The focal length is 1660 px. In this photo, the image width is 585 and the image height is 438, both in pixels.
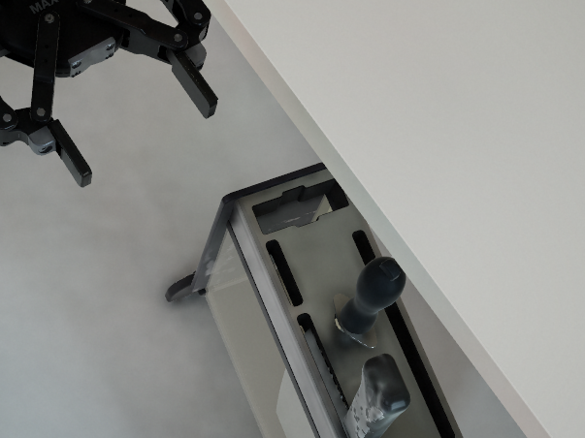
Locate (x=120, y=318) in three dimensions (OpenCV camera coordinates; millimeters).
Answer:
(-125, 73, 1208)

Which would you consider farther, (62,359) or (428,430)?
(62,359)

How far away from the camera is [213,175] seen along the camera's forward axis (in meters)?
1.258

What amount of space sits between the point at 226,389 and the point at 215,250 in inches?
5.19

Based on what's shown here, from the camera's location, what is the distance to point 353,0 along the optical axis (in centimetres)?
73.0

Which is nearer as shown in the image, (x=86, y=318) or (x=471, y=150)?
(x=471, y=150)

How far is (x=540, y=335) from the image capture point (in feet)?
2.262

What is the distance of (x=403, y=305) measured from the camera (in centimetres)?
102.4

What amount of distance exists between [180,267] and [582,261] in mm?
564

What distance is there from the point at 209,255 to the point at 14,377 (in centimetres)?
17.7

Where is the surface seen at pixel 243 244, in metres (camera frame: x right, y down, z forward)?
(-0.031, 0.016, 1.048)

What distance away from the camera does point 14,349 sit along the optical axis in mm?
1188

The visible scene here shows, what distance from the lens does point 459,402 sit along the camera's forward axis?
122.6 centimetres

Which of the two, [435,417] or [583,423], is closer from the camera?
[583,423]

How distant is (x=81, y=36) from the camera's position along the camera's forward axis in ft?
3.138

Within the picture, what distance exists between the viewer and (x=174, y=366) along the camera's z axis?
120.2cm

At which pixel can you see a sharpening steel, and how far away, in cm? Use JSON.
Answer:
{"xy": [387, 276], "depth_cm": 91.7}

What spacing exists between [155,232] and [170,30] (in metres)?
0.299
